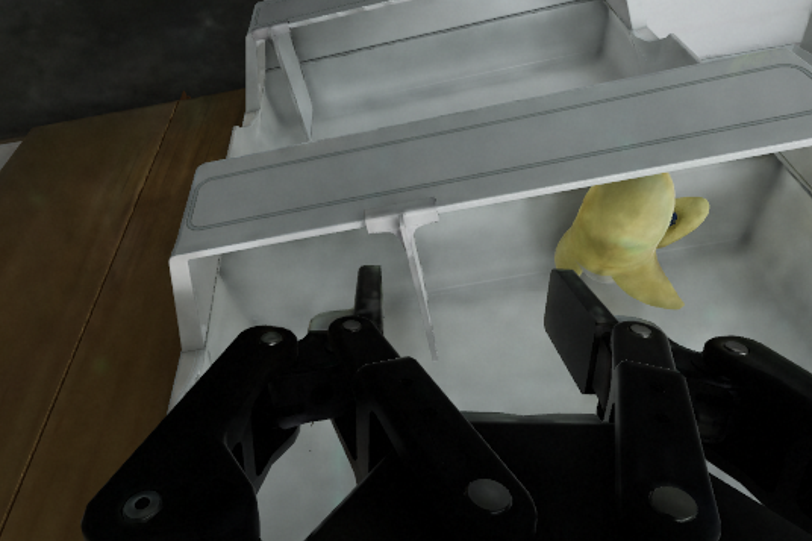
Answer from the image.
the yellow plush banana at pixel (626, 238) forward distance from tips along the tool axis ... 158 mm
the spot at (314, 158) depth ... 343 mm
the spot at (794, 161) depth ... 350 mm
left or right from the gripper to the spot at (314, 158) ... Left
left-right and up-down from the tool axis to the spot at (794, 161) ... 250 mm right, 1 mm up
